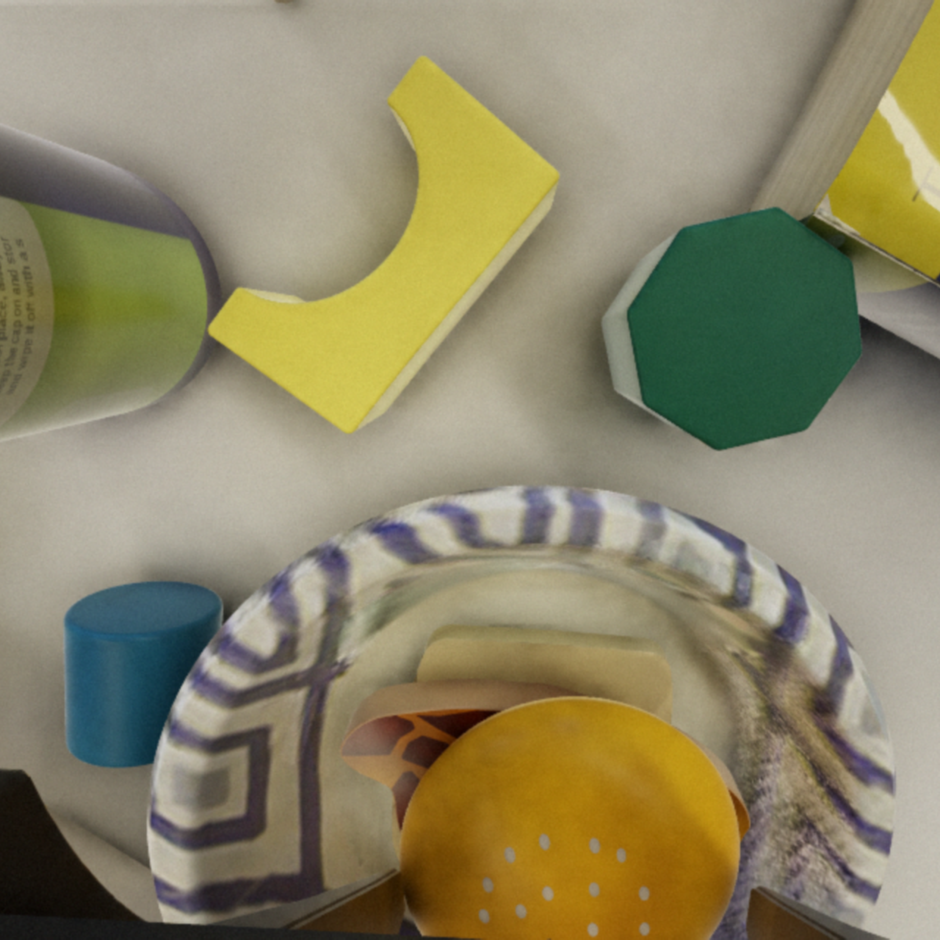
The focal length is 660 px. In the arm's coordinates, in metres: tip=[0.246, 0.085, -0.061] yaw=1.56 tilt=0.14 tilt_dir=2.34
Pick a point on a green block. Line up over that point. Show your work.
Green block: at (707, 316)
Where the gripper would land: (571, 861)
Gap right in the image ≈ 0.017 m
Gap up in the image ≈ 0.121 m
Image right, in the arm's axes = (cos(yaw), sin(yaw)) = (cos(1.56), sin(1.56)) = (0.011, 1.000)
Image up, in the arm's axes = (-sin(yaw), cos(yaw)) = (-1.000, 0.011)
Move = gap right × image right + gap up × image up = 0.017 × (0.011, 1.000) + 0.121 × (-1.000, 0.011) = (-0.121, 0.018) m
Goal = tip + move = (0.246, 0.085) + (-0.121, 0.018) = (0.125, 0.103) m
Distance to move = √((-0.121)² + 0.018²) = 0.122 m
Already lined up (within 0.02 m)? 0.122 ≥ 0.02, so no
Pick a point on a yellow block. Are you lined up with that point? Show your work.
Yellow block: at (356, 356)
Where the gripper would land: (571, 861)
Gap right in the image ≈ -0.042 m
Gap up in the image ≈ 0.113 m
Image right, in the arm's axes = (cos(yaw), sin(yaw)) = (cos(1.56), sin(1.56)) = (0.011, 1.000)
Image up, in the arm's axes = (-sin(yaw), cos(yaw)) = (-1.000, 0.011)
Move = gap right × image right + gap up × image up = -0.042 × (0.011, 1.000) + 0.113 × (-1.000, 0.011) = (-0.113, -0.041) m
Goal = tip + move = (0.246, 0.085) + (-0.113, -0.041) = (0.133, 0.044) m
Distance to move = √((-0.113)² + (-0.041)²) = 0.120 m
Lined up (within 0.02 m)? 0.120 ≥ 0.02, so no
